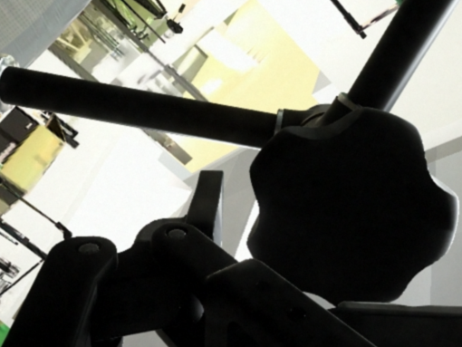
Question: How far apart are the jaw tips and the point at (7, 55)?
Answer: 192 millimetres

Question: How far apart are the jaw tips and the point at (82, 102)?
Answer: 148 millimetres

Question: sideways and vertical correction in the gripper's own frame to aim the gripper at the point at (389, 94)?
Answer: right: 23 millimetres / up: 21 millimetres

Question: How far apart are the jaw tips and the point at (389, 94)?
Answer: 56 millimetres

